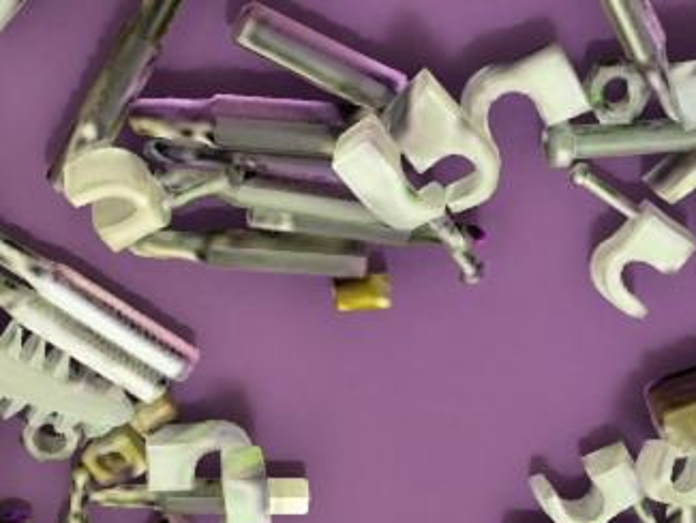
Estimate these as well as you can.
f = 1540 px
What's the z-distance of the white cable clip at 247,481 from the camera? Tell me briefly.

184 mm from the camera.

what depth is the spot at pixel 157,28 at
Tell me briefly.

Somewhere near 167 mm.

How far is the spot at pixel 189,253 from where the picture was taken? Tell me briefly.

The depth is 180 mm.

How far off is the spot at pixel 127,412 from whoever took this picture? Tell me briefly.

188 mm, roughly.

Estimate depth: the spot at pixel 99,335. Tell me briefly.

184 mm, roughly.

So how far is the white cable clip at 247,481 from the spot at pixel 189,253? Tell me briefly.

Close to 28 mm.

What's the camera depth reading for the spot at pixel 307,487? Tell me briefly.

196 mm, roughly.

